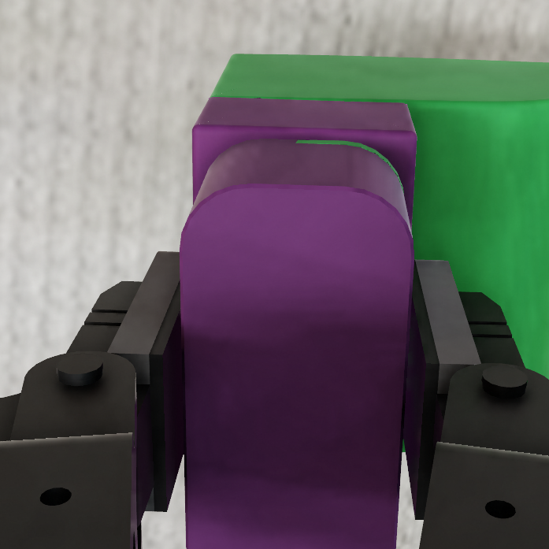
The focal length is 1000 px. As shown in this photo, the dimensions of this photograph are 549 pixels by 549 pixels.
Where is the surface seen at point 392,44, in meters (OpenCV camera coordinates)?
(0.028, -0.054, 0.230)

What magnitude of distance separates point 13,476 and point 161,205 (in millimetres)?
166

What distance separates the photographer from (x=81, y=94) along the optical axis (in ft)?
0.784

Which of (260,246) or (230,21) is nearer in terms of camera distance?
(260,246)

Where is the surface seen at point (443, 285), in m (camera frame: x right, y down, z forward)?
(0.024, 0.002, 0.139)

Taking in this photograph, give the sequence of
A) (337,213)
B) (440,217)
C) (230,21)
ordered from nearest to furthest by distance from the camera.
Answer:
(337,213) → (440,217) → (230,21)

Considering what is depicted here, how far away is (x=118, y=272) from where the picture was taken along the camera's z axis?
25.6 centimetres

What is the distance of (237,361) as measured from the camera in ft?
0.408

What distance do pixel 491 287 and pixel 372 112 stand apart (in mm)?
38

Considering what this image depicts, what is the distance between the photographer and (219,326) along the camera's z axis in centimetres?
12.3

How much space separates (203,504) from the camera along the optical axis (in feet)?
0.435

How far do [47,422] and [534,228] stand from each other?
3.50 inches

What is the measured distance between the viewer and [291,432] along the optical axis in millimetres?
128

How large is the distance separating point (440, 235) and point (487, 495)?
0.261 feet

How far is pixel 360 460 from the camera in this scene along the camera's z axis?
0.129m

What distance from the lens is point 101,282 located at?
0.257 metres

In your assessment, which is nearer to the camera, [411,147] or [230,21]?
[411,147]
